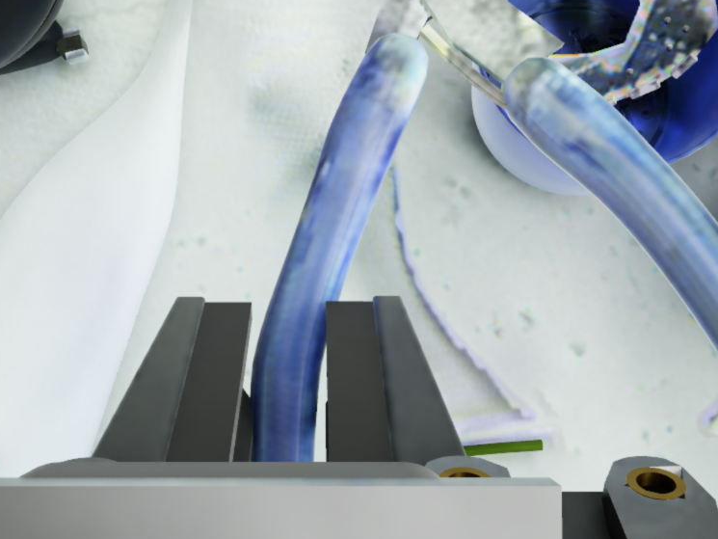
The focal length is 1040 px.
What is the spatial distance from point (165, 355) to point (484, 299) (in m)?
0.153

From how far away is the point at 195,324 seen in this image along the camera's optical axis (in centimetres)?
15.6

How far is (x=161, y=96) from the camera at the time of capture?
0.948 feet

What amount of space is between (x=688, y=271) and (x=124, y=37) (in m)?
0.186

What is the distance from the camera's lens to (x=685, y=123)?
0.275 meters

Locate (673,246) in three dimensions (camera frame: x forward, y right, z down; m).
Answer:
(0.171, 0.051, -0.004)

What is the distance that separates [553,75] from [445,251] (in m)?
0.115

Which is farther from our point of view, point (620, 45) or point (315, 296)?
point (620, 45)

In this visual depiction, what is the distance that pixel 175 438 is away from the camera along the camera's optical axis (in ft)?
0.416

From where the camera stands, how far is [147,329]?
28.5 centimetres

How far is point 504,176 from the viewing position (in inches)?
11.44

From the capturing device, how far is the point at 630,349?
284 millimetres

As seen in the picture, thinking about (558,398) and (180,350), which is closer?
(180,350)

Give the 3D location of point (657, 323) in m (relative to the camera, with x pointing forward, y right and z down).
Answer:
(0.285, 0.081, 0.015)

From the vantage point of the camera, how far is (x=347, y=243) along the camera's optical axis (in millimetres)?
171

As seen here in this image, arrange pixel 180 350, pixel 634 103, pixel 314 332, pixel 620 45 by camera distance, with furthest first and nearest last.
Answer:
pixel 634 103 > pixel 620 45 > pixel 314 332 > pixel 180 350

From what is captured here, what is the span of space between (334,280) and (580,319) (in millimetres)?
132
